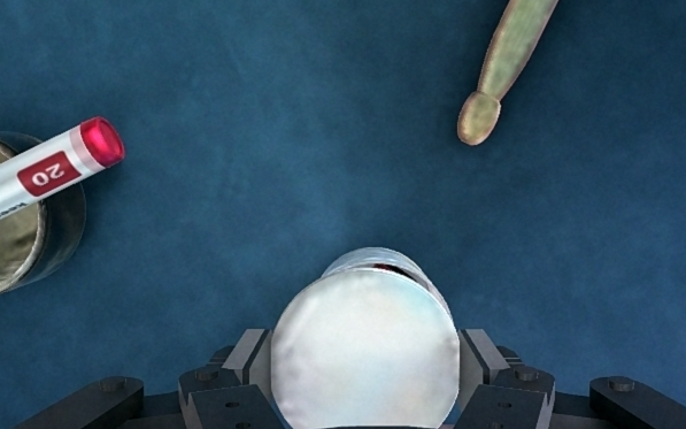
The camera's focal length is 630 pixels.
Identify whichever of the red white marker @ [31, 170] and point [102, 407] lies farther from the camera. Reply in plain English.
Between the red white marker @ [31, 170] and point [102, 407], the greater distance from the camera belongs to the red white marker @ [31, 170].
Identify whichever of point [653, 122] and point [359, 316] lies farther from the camera. Reply in plain English.
Between point [653, 122] and point [359, 316], the greater distance from the camera belongs to point [653, 122].
How far away does the wooden drumstick @ [502, 47] sit from the point where this was shot? Round it. Reply in plain English.
From the viewpoint of this photo, the wooden drumstick @ [502, 47] is 23 cm away.
how much further back is point [202, 28] compared to point [286, 401]
Round it. Reply in plain English.
The distance from the camera to point [202, 28] exceeds that to point [286, 401] by 7 cm.
